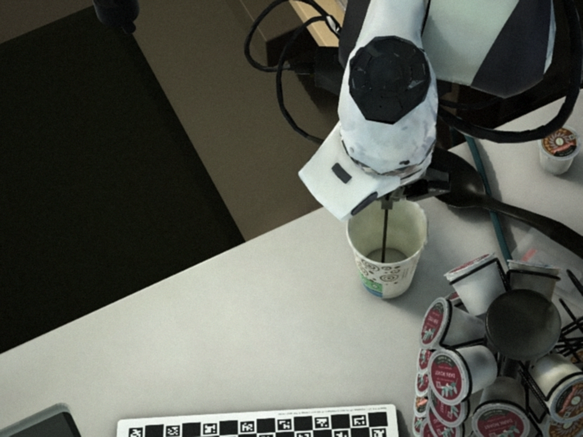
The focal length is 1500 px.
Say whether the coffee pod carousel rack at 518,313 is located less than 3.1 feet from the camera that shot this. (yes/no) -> no
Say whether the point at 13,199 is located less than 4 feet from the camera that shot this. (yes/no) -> no
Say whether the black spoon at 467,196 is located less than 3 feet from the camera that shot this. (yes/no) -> no
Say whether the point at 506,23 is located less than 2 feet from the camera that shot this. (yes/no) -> no
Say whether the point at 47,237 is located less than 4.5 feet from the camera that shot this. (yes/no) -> no
